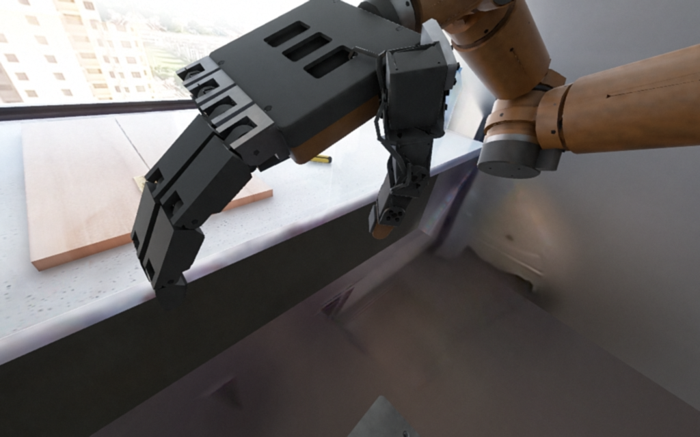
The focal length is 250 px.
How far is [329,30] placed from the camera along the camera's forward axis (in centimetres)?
19.2

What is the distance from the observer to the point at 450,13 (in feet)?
0.71

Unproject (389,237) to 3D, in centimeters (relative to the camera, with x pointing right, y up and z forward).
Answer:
(19.4, -9.3, 125.1)

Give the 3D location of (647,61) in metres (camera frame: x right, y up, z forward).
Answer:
(0.340, 0.179, 0.289)

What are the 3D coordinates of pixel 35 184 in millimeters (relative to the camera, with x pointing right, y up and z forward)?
(-532, 57, 429)

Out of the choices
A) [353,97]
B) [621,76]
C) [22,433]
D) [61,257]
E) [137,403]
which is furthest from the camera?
[137,403]

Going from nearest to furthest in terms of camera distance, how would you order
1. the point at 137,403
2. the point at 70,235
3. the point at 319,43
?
the point at 319,43
the point at 70,235
the point at 137,403

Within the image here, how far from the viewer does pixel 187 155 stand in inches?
6.31

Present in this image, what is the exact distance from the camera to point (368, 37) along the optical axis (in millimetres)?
179

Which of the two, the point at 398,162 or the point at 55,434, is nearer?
the point at 398,162

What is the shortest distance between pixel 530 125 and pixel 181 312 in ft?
2.65

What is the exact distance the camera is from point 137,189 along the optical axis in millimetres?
458

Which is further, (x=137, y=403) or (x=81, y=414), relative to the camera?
(x=137, y=403)

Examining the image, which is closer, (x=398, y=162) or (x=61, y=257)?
(x=398, y=162)

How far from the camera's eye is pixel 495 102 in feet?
1.49

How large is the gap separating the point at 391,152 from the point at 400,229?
45.29 inches

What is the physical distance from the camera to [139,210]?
182 mm

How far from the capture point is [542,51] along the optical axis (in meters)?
0.35

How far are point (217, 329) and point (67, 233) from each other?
47.2cm

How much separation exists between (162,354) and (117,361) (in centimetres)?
9.1

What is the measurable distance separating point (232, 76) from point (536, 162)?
440 millimetres

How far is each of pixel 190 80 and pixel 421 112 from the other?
0.17 metres

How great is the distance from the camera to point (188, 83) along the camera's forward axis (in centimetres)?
18.3
